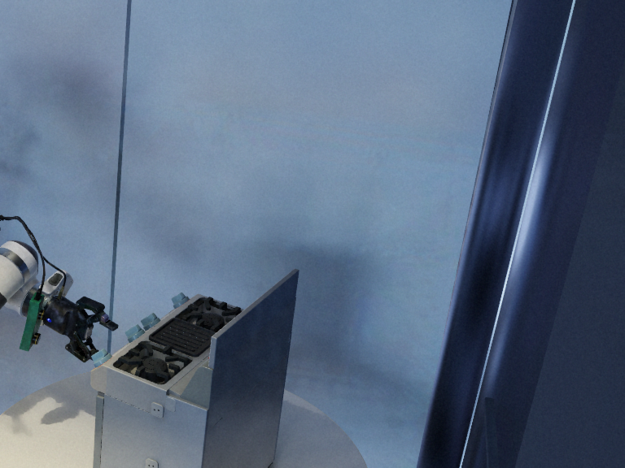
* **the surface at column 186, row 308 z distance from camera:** 2.40 m
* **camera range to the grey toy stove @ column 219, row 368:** 2.07 m
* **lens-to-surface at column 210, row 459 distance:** 2.16 m
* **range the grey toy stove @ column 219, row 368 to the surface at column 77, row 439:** 0.62 m
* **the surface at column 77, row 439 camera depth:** 2.52 m
